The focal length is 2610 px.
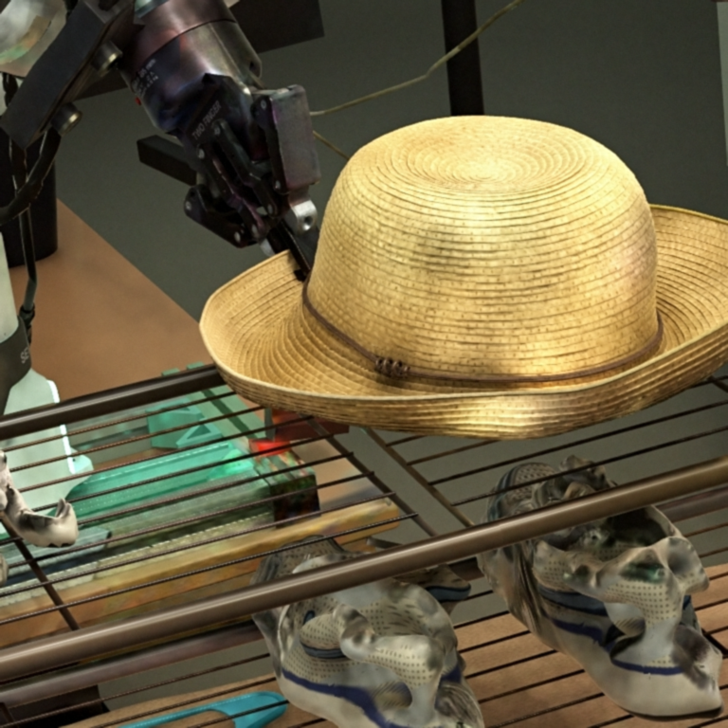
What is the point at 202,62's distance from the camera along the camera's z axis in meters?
1.527

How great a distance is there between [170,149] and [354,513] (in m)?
0.466

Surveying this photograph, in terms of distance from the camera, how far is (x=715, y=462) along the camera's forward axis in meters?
1.324

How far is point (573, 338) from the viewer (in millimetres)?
1334

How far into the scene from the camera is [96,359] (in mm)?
2411

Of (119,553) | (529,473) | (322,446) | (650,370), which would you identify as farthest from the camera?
(322,446)

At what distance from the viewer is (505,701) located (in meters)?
1.749

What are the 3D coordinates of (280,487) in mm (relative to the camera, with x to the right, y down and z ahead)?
(-65, 96, 2026)

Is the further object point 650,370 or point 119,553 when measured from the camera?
point 119,553

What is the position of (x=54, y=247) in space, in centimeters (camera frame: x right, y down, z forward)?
(-31.9, -12.0, 269.1)

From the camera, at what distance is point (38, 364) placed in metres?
2.420

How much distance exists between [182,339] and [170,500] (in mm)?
1074

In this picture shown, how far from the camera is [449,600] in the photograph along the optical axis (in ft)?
4.805

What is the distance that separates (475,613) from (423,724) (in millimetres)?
2111

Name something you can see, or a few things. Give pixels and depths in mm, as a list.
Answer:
- straw hat (427, 238): 1328 mm
- dark shoe rack (390, 561): 1267 mm

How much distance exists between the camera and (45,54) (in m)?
1.498

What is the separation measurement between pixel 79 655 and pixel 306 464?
213 mm

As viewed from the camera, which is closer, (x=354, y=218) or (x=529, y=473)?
(x=354, y=218)
